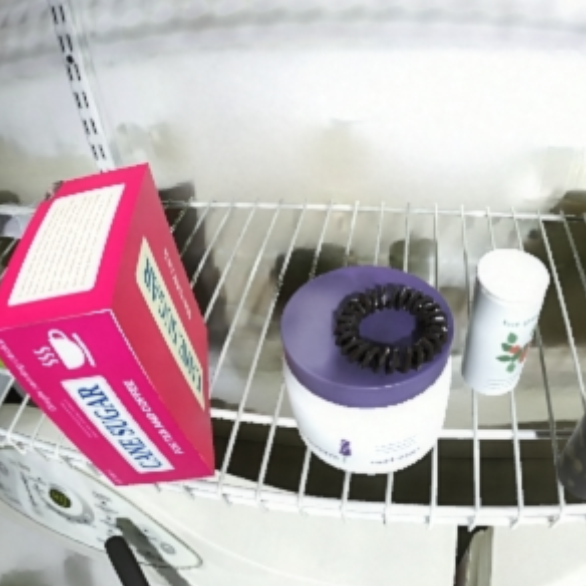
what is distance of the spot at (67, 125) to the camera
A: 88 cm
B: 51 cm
B: 51 cm
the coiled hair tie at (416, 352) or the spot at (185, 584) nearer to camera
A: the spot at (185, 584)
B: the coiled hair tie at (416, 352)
B: the coiled hair tie at (416, 352)
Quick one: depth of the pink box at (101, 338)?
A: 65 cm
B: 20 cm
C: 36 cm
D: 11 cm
B: 20 cm
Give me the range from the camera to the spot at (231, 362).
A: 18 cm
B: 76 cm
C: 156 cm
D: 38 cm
B: 76 cm
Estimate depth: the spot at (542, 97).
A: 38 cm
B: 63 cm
A: 38 cm
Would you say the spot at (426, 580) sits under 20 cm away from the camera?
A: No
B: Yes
A: No
